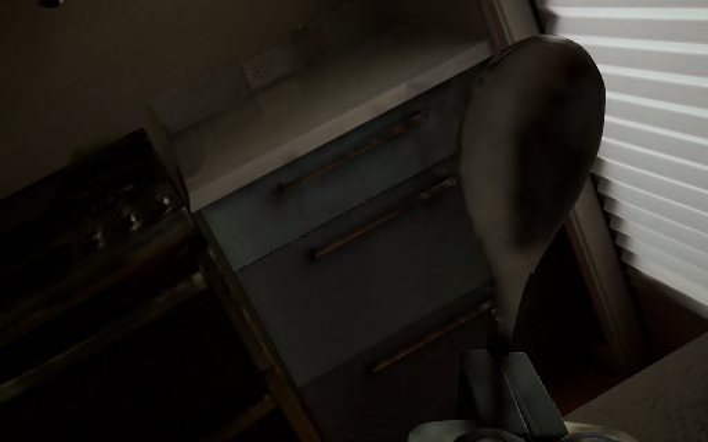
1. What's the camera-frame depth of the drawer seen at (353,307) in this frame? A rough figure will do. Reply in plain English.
The camera sees the drawer seen at (353,307) at a depth of 1.8 m.
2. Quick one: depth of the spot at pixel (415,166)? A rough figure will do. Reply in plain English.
Seen from the camera, the spot at pixel (415,166) lies at a depth of 1.7 m.
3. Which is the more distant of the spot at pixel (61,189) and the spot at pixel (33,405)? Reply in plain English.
Between the spot at pixel (61,189) and the spot at pixel (33,405), the object deeper in the scene is the spot at pixel (61,189).
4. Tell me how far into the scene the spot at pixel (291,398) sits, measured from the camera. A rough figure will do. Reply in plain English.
Seen from the camera, the spot at pixel (291,398) lies at a depth of 1.7 m.
